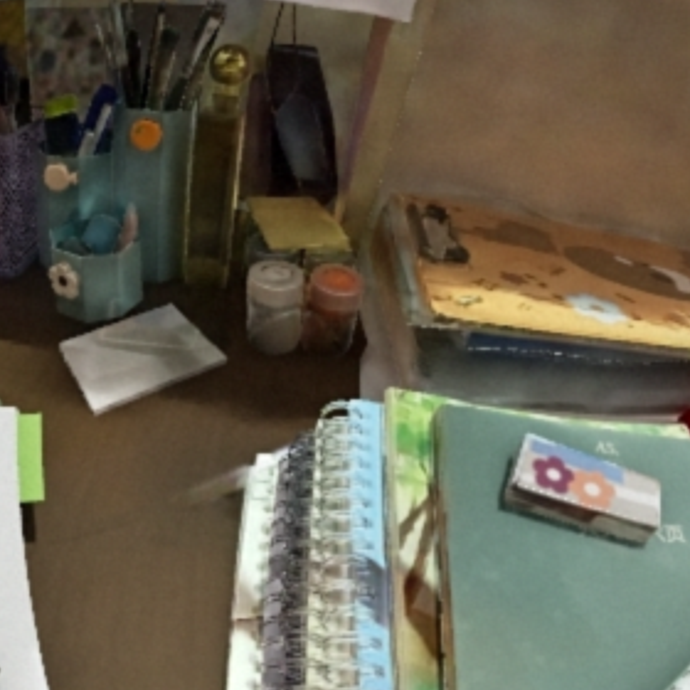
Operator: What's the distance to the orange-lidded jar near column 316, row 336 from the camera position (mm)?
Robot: 327 millimetres
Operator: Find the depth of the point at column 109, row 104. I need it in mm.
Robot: 300 millimetres
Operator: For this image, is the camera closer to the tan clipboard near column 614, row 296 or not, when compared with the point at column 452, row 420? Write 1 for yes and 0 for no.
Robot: 0
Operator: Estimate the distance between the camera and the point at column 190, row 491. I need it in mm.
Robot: 240 millimetres
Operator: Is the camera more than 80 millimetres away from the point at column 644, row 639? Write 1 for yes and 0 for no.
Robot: 1
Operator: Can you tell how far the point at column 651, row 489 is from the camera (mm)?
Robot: 179 millimetres
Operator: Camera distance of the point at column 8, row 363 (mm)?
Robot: 279 millimetres
